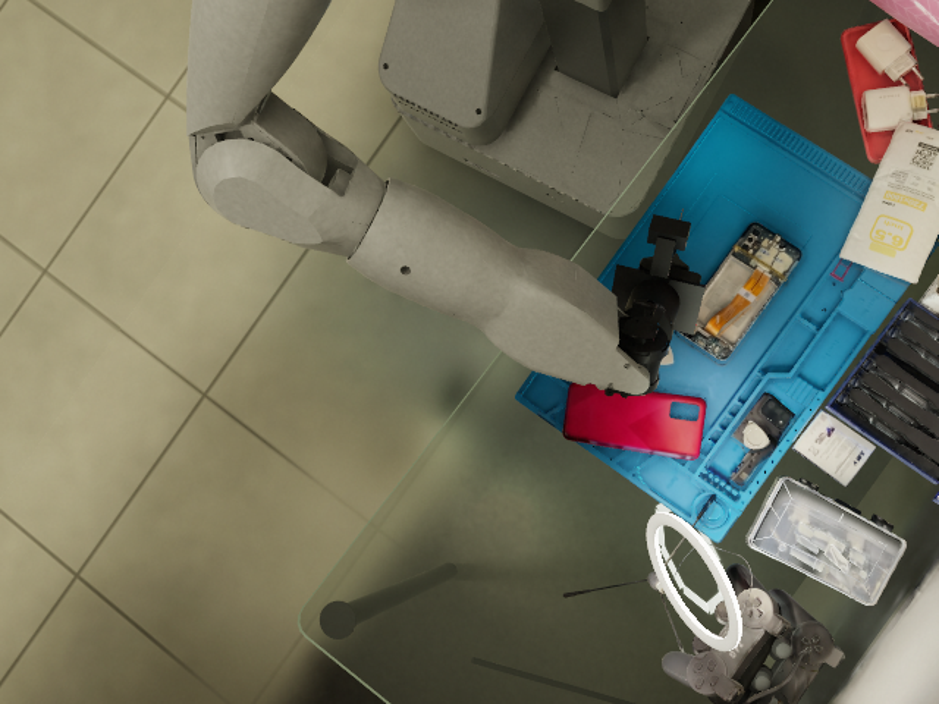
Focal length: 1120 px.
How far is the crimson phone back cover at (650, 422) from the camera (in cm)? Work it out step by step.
Real span ≈ 16.7 cm
Edge pixels: (564, 410), (702, 430)
Apparent span = √((702 - 564)² + (430 - 410)²) = 139 px
Depth = focal length × real span / apparent span = 1120 × 16.7 / 139 = 134.6 cm
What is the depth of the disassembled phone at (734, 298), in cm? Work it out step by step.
Real span ≈ 16.6 cm
Edge pixels: (701, 347), (779, 234)
Apparent span = √((779 - 701)² + (347 - 234)²) = 137 px
Depth = focal length × real span / apparent span = 1120 × 16.6 / 137 = 135.7 cm
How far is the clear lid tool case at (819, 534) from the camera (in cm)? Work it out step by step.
Real span ≈ 15.9 cm
Edge pixels: (761, 505), (893, 571)
Apparent span = √((893 - 761)² + (571 - 505)²) = 148 px
Depth = focal length × real span / apparent span = 1120 × 15.9 / 148 = 120.3 cm
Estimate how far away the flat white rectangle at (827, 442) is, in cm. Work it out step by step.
Real span ≈ 7.6 cm
Edge pixels: (807, 428), (861, 467)
Apparent span = √((861 - 807)² + (467 - 428)²) = 67 px
Depth = focal length × real span / apparent span = 1120 × 7.6 / 67 = 127.0 cm
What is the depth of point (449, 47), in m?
1.830
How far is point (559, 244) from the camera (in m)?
2.178
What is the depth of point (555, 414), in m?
1.396
